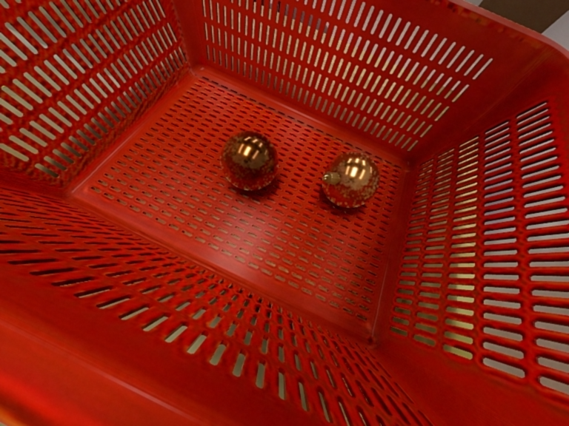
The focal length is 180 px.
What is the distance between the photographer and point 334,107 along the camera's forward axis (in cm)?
20.2

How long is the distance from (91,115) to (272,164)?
152mm

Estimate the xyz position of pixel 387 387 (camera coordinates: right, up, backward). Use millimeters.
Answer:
(50, -85, -90)

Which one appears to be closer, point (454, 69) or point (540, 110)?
point (540, 110)

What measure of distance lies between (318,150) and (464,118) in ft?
0.44

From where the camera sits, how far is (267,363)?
66mm

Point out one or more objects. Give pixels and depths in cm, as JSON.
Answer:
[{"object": "red plastic basket", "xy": [101, 353], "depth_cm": 4.2}, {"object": "shiny bronze ball ornament", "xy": [242, 163], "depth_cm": 13.5}]

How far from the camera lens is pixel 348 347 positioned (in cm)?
11.8

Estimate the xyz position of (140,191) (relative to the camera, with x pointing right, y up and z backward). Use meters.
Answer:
(-0.125, 0.018, -0.161)

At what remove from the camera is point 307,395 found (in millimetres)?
60

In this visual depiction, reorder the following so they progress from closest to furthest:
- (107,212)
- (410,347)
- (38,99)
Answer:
(410,347), (107,212), (38,99)

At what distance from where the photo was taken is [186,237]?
153mm

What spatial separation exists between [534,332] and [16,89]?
30.9 cm

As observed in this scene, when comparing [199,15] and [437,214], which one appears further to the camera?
[199,15]

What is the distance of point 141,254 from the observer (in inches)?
4.38

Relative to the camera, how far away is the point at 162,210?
15.8 cm

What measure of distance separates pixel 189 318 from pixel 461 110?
256 mm

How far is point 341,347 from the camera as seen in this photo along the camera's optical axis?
0.11 m
